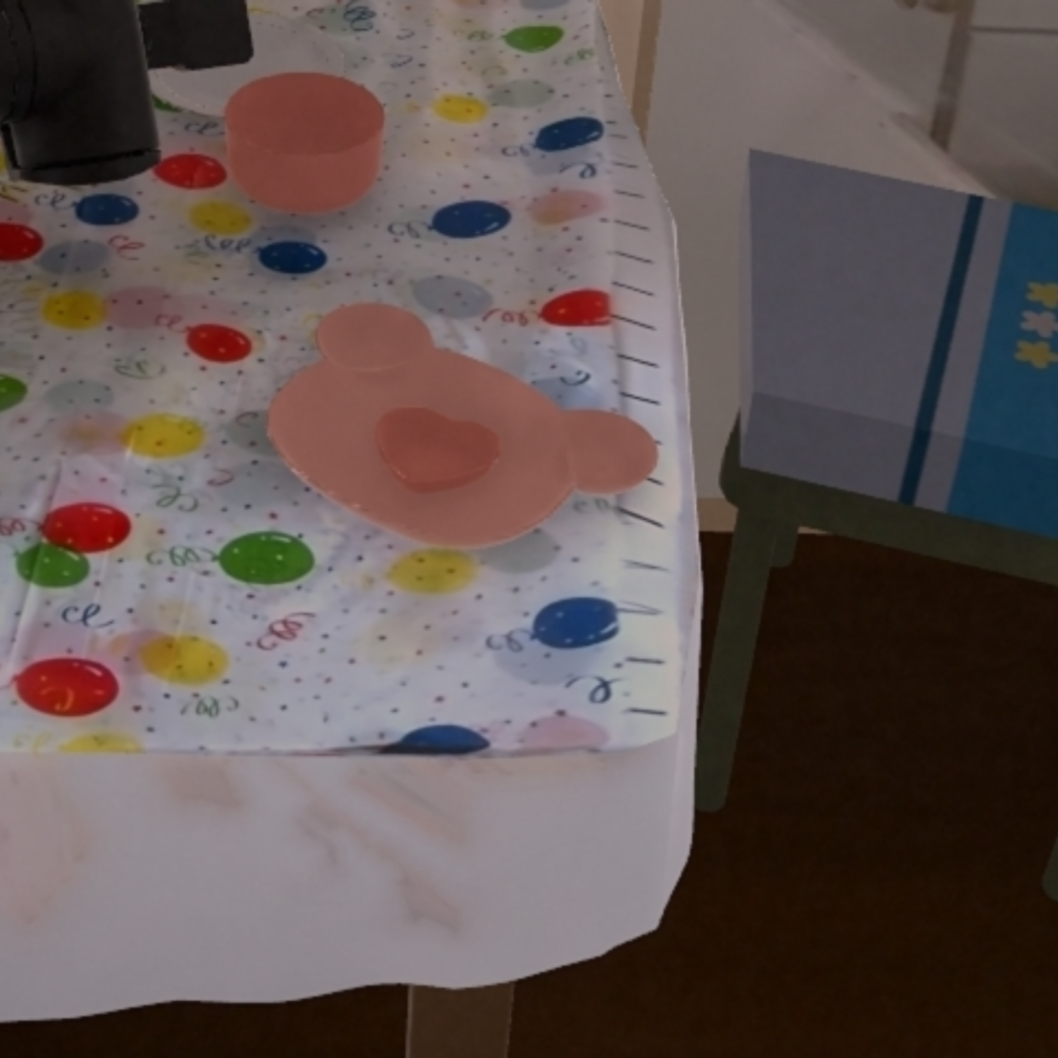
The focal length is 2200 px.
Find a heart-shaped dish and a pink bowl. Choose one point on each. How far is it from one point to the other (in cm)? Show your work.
Heart-shaped dish: pixel (433, 463), depth ≈ 130.2 cm
Pink bowl: pixel (338, 137), depth ≈ 155.0 cm
Gap across the image ≈ 25.0 cm
Depth gap = 155.0 − 130.2 = 24.8 cm
Total distance = √(gap across the image² + depth gap²) = √(25.0² + 24.8²) = 35.2 cm
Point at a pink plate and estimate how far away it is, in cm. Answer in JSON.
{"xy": [318, 439], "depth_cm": 130.9}
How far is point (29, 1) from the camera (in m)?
1.122
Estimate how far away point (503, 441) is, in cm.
132.2
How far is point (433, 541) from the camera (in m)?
1.223
